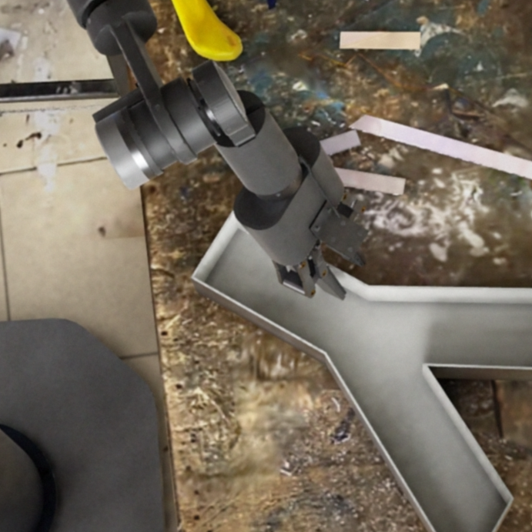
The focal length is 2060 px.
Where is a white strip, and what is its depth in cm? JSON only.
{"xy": [510, 163], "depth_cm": 185.9}
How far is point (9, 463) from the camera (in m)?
2.531
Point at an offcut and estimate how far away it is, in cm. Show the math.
Pixel: (378, 42)
Endpoints: (340, 40), (420, 40)
Apparent span = 420 - 340 = 80 px
Physical span ≈ 7.3 cm
Depth = focal length * physical span / apparent span = 2060 * 7.3 / 80 = 188.0 cm
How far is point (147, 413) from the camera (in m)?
2.793
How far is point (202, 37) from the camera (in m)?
1.912
